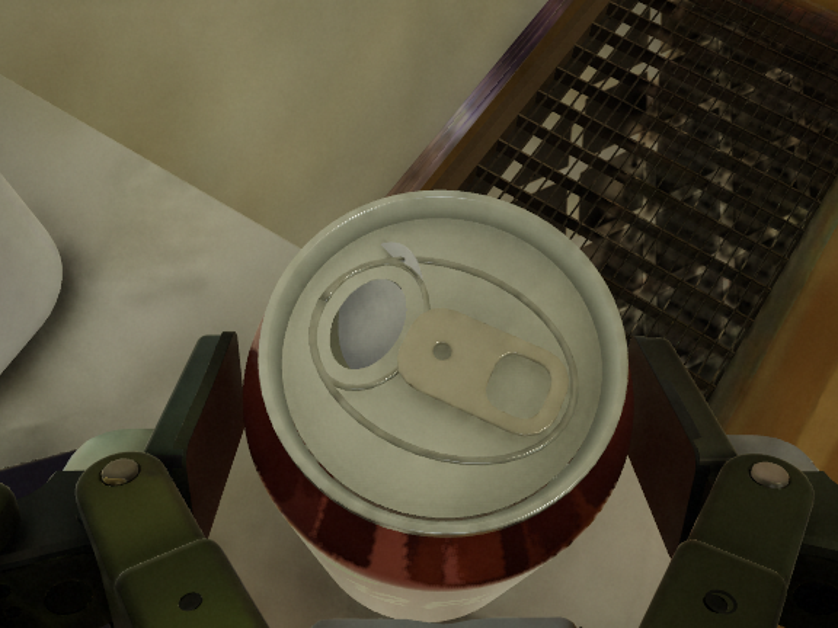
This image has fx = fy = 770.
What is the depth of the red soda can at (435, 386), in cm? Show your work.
True size ~ 6.1 cm
Endpoints: (319, 232), (560, 552)
Apparent size = sqrt((560 - 319)**2 + (552 - 232)**2) = 401 px
Distance from the camera = focal length * true size / apparent size = 770 * 6.1 / 401 = 11.7 cm
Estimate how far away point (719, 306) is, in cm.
98.2
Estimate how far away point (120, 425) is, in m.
0.235
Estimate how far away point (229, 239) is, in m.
0.261
